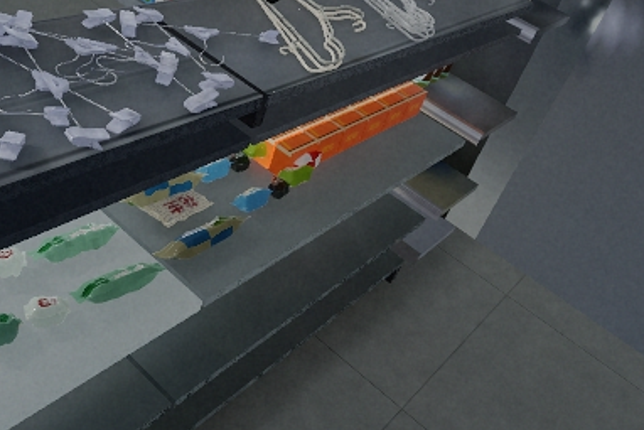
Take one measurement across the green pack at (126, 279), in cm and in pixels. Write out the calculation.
Physical span ≈ 18.3 cm
Opposite edges: (74, 298), (163, 266)
Span in the image = sqrt((163 - 74)^2 + (298 - 266)^2) = 95 px
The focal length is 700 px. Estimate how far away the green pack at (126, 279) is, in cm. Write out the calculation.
Depth = focal length * physical span / span in the image = 700 * 18.3 / 95 = 134.8 cm
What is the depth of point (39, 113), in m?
0.864
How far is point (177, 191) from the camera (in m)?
1.510
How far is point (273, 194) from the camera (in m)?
1.663
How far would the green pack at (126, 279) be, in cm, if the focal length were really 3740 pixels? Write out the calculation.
Depth = focal length * physical span / span in the image = 3740 * 18.3 / 95 = 720.4 cm
